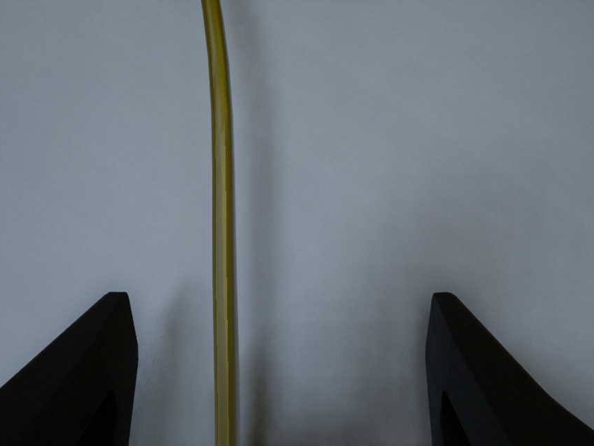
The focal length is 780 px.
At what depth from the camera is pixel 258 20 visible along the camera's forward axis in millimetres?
152

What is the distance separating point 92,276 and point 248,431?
0.042 metres

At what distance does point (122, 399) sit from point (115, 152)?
0.177ft

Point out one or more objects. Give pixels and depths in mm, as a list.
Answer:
- yellow glasses (220,272): 114 mm

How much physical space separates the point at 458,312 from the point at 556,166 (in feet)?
0.179

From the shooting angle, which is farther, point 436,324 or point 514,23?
point 514,23

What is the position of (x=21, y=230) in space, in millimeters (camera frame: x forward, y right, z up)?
(150, -53, -1)

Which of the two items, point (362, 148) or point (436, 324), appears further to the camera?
point (362, 148)

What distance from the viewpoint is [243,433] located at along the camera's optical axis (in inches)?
5.76

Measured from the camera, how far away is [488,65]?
0.496 ft

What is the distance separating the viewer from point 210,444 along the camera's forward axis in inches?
5.76

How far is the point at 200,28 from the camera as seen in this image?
15.2cm

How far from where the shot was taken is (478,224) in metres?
0.149

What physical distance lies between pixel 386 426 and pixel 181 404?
0.127 ft

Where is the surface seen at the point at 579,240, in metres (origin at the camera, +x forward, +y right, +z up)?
(0.149, 0.054, -0.003)

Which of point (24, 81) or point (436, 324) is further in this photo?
point (24, 81)

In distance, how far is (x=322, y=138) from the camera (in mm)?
150

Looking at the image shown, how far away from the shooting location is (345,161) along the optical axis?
150mm
